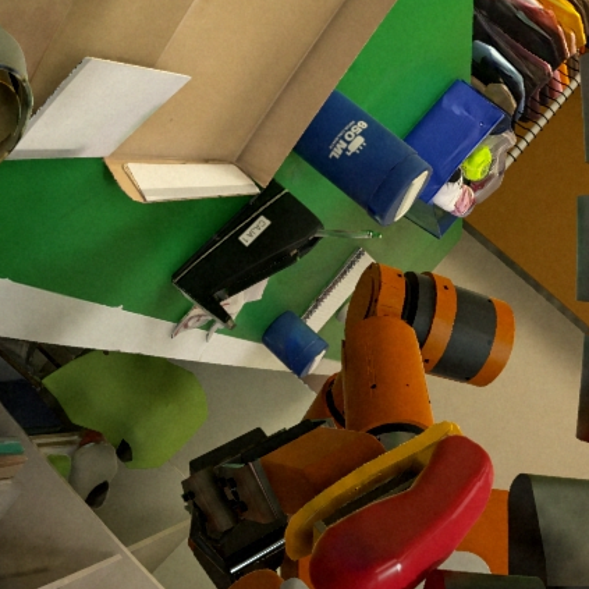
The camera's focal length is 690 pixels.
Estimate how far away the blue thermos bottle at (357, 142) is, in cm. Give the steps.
Physical size ≈ 8.2 cm
Endpoints: (328, 179), (376, 119)
Size in the image = √((376 - 328)² + (179 - 119)²) = 77 px
Depth = focal length · physical size / size in the image = 690 · 8.2 / 77 = 73.5 cm
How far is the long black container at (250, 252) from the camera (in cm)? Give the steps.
Physical size ≈ 16.4 cm
Endpoints: (197, 306), (302, 202)
Size in the image = √((302 - 197)² + (306 - 202)²) = 148 px
Depth = focal length · physical size / size in the image = 690 · 16.4 / 148 = 76.5 cm
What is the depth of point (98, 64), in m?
0.37
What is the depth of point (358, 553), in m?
0.15
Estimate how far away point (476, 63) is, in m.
1.93
